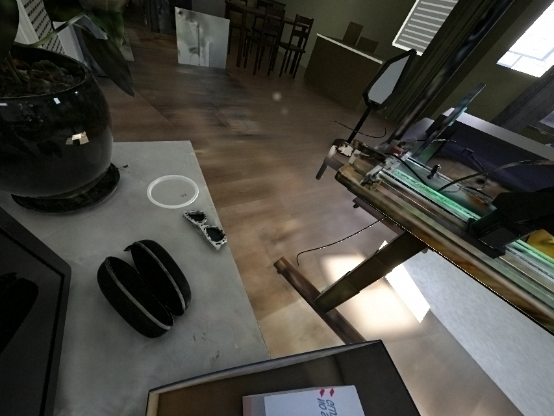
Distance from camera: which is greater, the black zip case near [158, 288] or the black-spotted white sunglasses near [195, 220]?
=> the black-spotted white sunglasses
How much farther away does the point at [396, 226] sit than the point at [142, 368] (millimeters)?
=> 1299 mm
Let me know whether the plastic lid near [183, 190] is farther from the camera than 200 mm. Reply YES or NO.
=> YES
